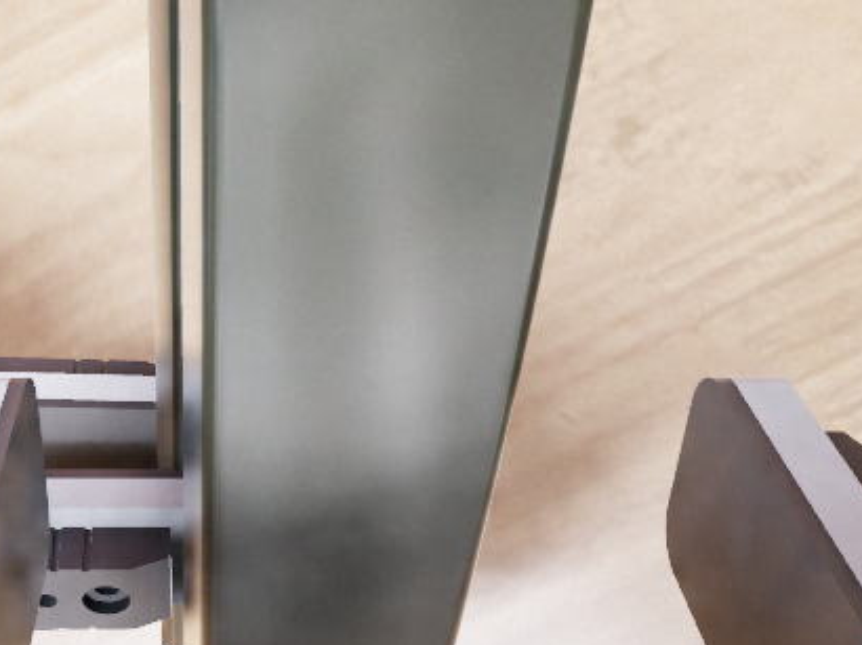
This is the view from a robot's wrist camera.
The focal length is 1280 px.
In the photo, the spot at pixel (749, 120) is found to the right of the gripper.
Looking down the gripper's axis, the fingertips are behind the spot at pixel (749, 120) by 19.1 cm.
